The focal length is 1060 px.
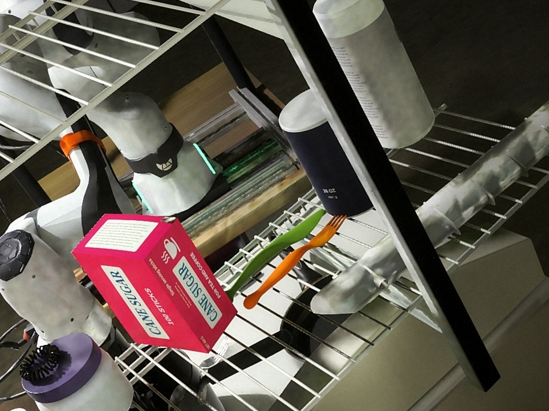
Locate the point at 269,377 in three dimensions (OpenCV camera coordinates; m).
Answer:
(-0.007, 0.259, 1.593)

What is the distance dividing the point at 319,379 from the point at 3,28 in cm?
67.3

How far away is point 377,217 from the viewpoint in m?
1.777

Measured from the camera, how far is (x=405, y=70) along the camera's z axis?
127.0cm

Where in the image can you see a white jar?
(114, 395)

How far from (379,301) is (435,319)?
27.3 cm

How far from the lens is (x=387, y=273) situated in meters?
1.116

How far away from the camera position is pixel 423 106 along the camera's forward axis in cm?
130.2

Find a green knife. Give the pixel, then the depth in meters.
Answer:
(293, 233), 1.269 meters

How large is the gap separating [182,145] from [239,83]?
425 mm

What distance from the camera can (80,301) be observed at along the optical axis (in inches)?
53.54

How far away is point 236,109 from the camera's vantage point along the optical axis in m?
2.381

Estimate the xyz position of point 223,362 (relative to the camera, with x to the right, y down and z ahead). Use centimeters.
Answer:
(-7.1, 21.8, 146.3)

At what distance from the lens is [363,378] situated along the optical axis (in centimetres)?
134.3

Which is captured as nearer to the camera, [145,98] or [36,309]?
[36,309]

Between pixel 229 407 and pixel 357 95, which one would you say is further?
pixel 229 407

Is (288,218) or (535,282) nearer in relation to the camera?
(288,218)

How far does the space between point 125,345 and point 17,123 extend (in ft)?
1.118

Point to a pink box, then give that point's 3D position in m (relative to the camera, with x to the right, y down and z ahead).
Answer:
(181, 313), at (-0.101, 0.117, 1.141)

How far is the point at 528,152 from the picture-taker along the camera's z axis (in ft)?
3.823
